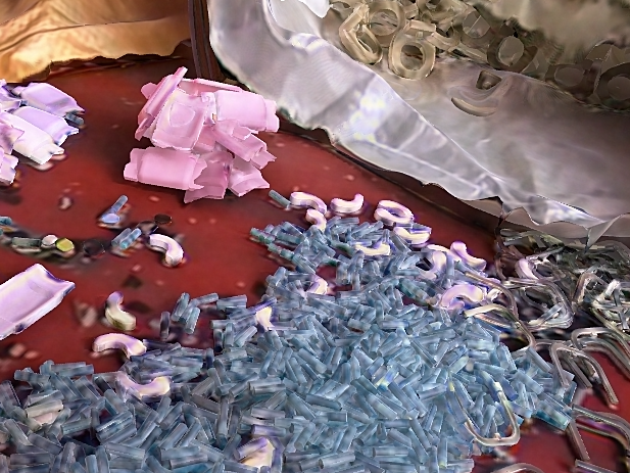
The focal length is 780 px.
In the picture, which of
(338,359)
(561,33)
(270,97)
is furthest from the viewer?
(561,33)

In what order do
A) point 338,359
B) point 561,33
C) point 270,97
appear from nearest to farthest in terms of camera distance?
1. point 338,359
2. point 270,97
3. point 561,33

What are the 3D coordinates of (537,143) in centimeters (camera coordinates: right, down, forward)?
(8.9, -3.7, 32.0)

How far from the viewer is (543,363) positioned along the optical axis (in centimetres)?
20.3

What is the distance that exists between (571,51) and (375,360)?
0.669ft

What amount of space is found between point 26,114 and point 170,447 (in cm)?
14.6

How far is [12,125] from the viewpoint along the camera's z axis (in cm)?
23.0

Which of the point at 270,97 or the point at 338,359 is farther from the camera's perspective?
the point at 270,97

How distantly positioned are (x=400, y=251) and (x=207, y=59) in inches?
4.33

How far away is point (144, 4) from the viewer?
336 millimetres

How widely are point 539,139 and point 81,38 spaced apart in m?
0.186

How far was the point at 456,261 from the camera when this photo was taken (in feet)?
0.782

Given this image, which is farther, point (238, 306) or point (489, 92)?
point (489, 92)

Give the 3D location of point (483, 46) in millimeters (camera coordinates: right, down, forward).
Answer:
(76, -85, 358)

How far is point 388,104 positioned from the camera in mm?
287

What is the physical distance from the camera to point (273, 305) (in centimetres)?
20.2

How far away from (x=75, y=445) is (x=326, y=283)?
3.40 inches

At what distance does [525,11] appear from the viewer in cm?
33.8

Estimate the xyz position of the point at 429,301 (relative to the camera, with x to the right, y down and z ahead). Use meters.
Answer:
(0.032, 0.018, 0.219)

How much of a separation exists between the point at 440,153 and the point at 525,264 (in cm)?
6.2

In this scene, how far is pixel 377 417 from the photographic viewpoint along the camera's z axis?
170 millimetres

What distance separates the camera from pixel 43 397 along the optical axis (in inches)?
6.35
